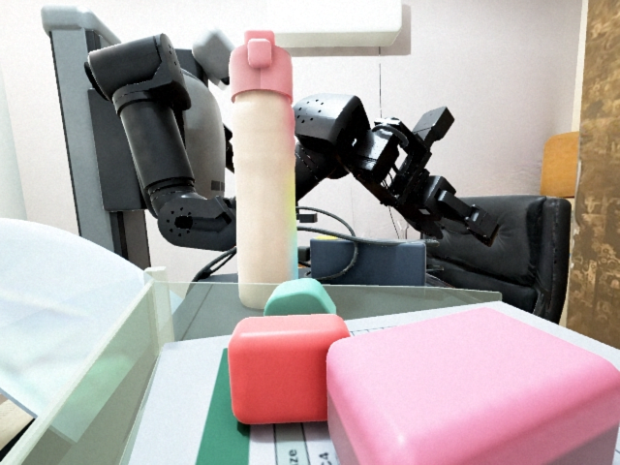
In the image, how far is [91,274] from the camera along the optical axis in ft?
0.720

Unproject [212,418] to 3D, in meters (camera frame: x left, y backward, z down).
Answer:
(0.045, -0.123, 0.085)

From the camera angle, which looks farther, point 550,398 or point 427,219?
point 427,219

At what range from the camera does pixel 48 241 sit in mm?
218

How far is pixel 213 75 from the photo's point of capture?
663 millimetres

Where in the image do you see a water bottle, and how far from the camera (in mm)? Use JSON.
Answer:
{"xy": [274, 177], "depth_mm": 250}

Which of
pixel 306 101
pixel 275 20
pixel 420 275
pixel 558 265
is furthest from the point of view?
pixel 275 20

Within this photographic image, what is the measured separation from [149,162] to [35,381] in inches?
15.21

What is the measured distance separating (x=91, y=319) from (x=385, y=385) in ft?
0.665

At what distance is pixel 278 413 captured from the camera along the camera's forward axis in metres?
0.113

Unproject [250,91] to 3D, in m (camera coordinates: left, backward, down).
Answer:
(0.054, -0.244, -0.128)

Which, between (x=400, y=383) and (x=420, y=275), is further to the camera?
(x=420, y=275)

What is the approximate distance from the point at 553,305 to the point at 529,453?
75.9cm

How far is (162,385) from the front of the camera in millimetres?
146

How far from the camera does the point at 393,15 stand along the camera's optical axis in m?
1.637

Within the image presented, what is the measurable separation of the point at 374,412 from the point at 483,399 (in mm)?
29

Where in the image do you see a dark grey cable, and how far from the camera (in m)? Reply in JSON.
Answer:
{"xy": [316, 229], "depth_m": 0.313}

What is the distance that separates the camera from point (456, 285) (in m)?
0.912

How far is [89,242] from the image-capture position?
0.288 m
